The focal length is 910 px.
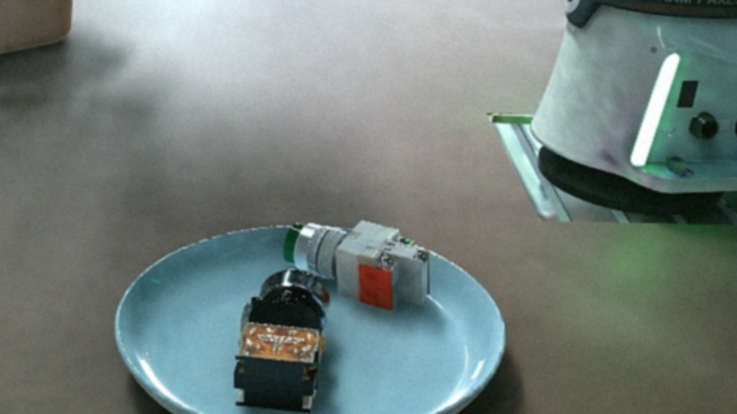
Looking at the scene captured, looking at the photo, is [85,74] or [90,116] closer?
[90,116]

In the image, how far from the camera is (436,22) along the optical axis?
1.050 m

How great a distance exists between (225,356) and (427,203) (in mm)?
219

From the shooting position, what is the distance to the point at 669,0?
22.60 inches

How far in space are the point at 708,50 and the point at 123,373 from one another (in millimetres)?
409

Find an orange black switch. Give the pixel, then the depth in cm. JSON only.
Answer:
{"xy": [270, 323], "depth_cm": 40.2}

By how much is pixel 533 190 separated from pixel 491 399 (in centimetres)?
25.4

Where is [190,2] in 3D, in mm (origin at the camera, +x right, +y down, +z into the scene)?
(-208, -240, 1064)

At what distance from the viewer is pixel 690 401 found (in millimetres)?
426

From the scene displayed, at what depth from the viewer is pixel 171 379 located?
0.407m

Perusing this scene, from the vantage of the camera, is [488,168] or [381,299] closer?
[381,299]

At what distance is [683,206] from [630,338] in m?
0.178

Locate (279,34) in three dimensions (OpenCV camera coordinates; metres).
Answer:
(-0.094, -0.182, 0.961)

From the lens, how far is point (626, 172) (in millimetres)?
608

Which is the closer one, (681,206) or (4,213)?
(4,213)

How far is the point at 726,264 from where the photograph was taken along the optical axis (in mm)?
554

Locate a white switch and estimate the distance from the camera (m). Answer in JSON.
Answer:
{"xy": [386, 276], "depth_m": 0.461}

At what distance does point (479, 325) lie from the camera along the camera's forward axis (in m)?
0.452

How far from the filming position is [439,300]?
1.576 ft
